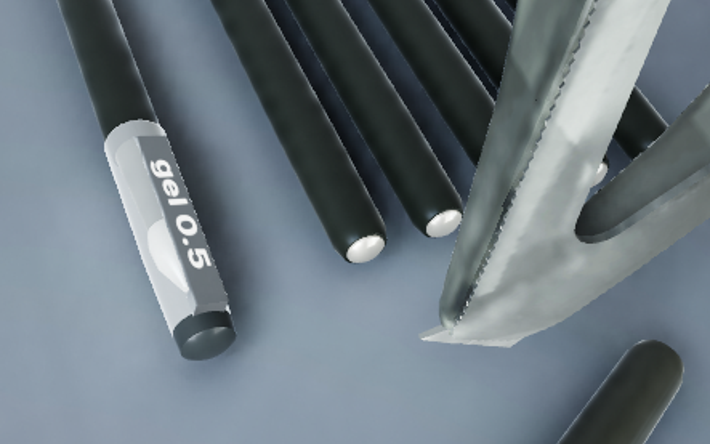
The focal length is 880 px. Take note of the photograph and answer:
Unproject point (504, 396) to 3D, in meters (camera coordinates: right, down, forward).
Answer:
(0.025, 0.029, 0.146)

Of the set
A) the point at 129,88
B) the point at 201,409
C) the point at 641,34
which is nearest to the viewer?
the point at 641,34

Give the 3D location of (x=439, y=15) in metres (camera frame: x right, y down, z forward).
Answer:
(0.020, -0.048, 0.204)

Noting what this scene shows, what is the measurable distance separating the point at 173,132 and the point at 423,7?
59 mm

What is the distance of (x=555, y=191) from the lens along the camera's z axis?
0.290 feet

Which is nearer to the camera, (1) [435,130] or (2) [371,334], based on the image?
(2) [371,334]

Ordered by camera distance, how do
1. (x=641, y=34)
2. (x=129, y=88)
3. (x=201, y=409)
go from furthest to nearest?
(x=129, y=88)
(x=201, y=409)
(x=641, y=34)

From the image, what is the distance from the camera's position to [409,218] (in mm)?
162

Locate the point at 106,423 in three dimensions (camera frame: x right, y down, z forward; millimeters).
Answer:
(-39, 31, 140)

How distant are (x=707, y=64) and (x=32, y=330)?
153 mm

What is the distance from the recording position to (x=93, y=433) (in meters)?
0.14

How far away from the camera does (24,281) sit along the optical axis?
15.5 cm

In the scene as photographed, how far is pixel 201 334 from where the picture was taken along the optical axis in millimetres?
139

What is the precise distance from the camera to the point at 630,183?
0.335 feet

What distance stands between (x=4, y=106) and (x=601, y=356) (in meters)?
0.12

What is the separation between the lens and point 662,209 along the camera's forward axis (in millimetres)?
97

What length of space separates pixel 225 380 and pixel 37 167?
0.06m

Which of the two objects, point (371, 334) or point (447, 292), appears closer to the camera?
point (447, 292)

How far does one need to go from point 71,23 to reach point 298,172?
0.06 m

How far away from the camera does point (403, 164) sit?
0.533 feet

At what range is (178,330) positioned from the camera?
14.1 cm

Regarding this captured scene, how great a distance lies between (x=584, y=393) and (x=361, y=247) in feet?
0.15

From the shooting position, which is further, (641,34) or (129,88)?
(129,88)
